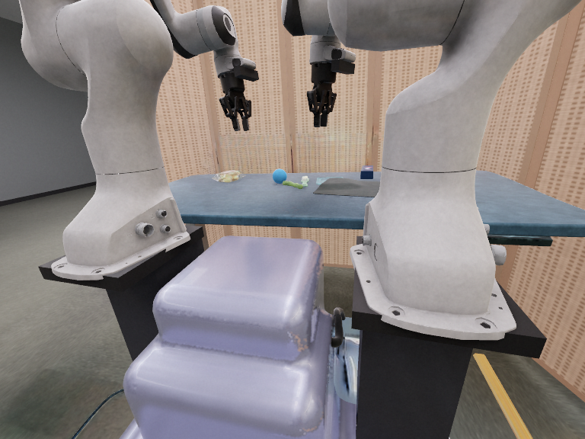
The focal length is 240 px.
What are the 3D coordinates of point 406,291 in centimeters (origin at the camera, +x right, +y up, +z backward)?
(12.0, -7.6, -25.4)

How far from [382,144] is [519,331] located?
128.7 cm

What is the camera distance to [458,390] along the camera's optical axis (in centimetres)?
34.7

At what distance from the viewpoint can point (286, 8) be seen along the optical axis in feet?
1.830

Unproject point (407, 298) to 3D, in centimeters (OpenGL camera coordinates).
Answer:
(12.1, -8.3, -25.5)

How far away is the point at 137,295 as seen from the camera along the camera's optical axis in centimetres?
46.8

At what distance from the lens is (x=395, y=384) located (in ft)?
1.226

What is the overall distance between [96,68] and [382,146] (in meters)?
1.306

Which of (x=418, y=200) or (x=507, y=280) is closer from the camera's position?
(x=418, y=200)

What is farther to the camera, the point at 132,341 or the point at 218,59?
the point at 218,59

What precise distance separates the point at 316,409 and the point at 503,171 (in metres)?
1.243

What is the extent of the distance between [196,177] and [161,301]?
1119mm

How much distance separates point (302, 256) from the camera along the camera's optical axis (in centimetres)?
36.7

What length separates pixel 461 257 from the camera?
239 mm

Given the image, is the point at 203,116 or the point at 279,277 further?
the point at 203,116

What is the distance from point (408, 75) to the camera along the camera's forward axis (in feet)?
4.041

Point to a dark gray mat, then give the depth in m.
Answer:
[367,191], 0.827 m

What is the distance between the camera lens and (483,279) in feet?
0.767
